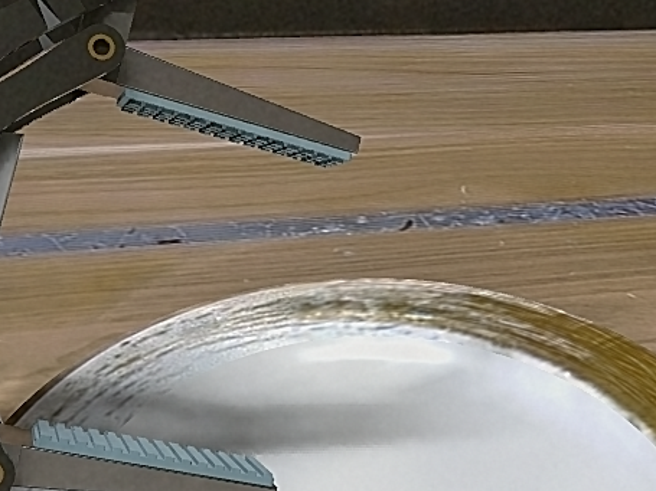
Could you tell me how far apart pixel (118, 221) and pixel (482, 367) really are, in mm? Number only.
199
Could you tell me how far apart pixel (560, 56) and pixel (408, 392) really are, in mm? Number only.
391
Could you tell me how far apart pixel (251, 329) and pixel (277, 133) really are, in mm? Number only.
149
